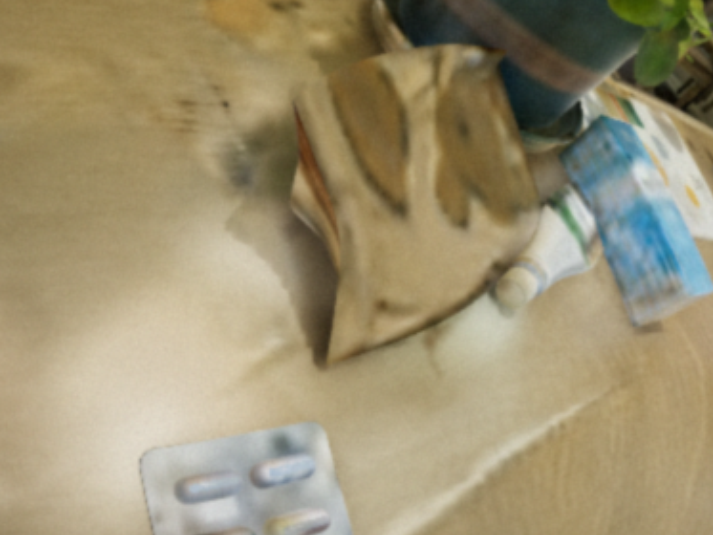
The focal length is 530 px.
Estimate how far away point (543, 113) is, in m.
0.264
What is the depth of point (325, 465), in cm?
15.4
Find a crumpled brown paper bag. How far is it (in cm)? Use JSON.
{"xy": [440, 184], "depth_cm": 20.6}
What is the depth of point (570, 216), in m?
0.249
